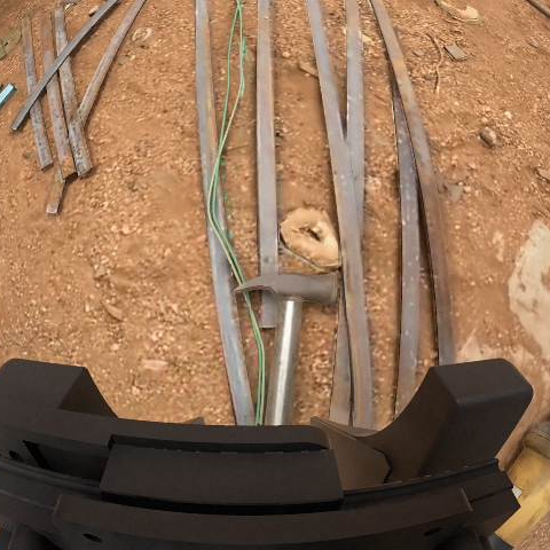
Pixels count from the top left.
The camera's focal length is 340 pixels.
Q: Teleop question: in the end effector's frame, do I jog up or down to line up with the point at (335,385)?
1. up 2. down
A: 2
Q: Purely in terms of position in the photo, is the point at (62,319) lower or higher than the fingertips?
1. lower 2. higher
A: 2
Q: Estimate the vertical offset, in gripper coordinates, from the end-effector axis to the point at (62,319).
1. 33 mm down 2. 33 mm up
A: 1
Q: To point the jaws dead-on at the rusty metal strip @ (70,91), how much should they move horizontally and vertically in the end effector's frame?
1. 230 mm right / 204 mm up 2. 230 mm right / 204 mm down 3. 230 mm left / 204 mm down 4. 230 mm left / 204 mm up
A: 4
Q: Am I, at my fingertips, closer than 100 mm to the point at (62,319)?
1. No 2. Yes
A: 1
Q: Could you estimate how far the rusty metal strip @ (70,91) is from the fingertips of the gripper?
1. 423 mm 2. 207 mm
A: 1
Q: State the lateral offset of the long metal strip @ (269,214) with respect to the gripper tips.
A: 14 mm right
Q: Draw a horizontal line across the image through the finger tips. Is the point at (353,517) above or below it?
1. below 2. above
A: 1
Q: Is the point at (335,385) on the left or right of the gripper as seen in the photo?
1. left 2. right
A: 2
